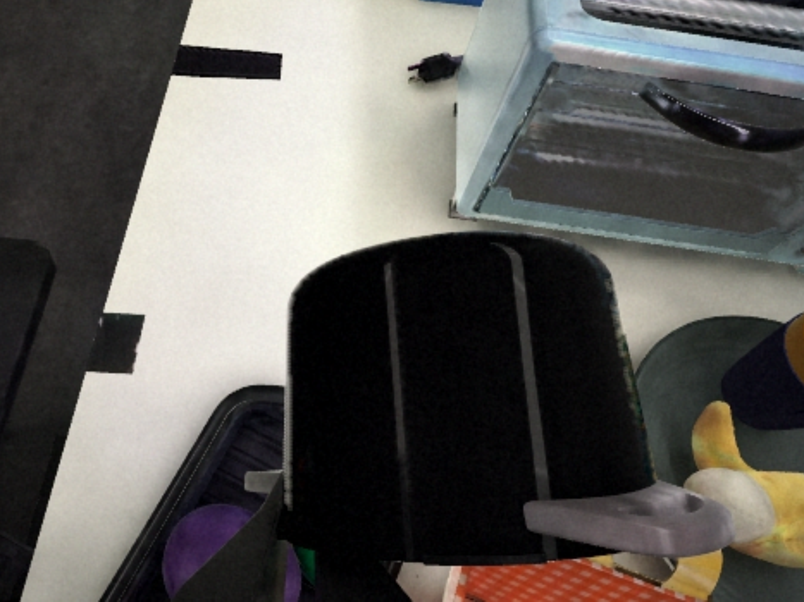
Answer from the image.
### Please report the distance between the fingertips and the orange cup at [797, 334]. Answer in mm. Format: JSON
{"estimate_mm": 364}

